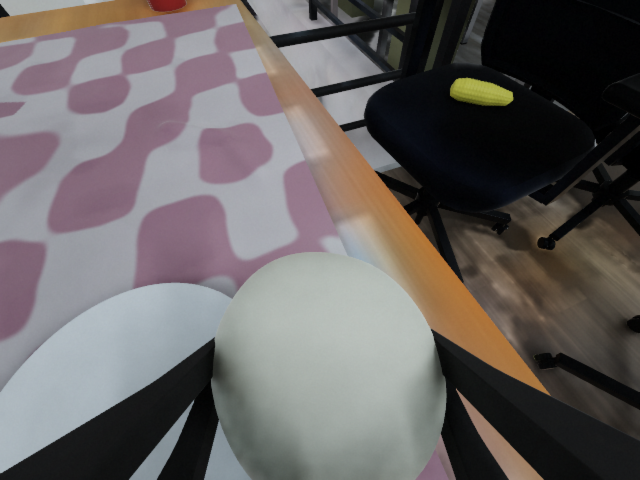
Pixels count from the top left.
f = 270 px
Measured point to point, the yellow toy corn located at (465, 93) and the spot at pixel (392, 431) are 85 cm apart.
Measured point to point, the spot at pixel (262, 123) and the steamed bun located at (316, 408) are 30 cm apart.
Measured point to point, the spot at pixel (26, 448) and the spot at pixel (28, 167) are 26 cm apart.
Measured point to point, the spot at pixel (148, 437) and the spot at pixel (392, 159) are 140 cm apart.
